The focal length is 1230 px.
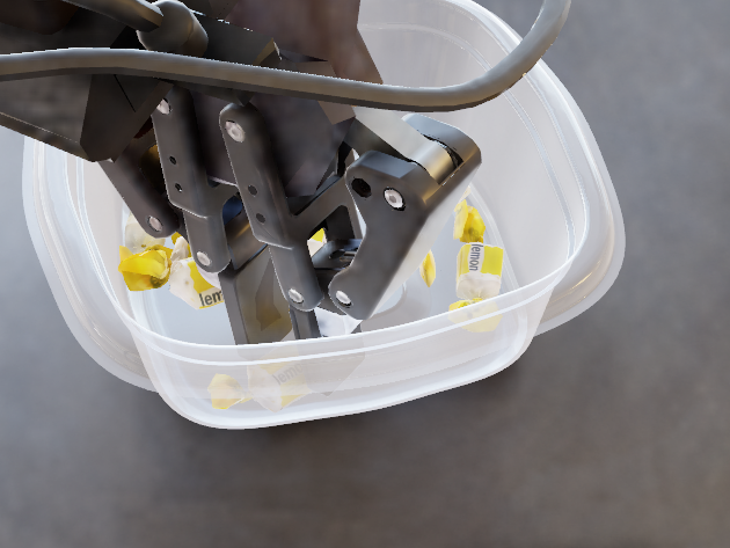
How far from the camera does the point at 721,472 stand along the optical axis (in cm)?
37.0

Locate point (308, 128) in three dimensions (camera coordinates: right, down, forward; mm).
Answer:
(-14, -36, 302)

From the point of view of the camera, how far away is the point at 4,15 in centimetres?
19.7

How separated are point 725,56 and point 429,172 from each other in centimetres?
27.3

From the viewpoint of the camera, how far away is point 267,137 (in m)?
0.312

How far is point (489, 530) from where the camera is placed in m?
0.356

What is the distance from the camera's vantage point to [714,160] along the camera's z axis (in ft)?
1.549

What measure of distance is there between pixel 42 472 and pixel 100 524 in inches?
1.04

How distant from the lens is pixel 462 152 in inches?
11.84

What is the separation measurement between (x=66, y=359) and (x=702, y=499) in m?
0.204

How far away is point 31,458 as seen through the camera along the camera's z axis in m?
0.372

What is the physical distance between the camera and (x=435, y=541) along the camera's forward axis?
0.353 metres

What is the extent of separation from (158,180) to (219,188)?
0.037 metres

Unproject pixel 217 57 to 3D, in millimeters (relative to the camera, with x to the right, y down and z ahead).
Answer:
(-22, -32, 186)

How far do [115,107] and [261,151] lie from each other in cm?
11.9

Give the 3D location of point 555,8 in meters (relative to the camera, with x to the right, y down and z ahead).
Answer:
(0.033, -0.046, 0.210)

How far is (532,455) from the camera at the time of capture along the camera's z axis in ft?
1.227
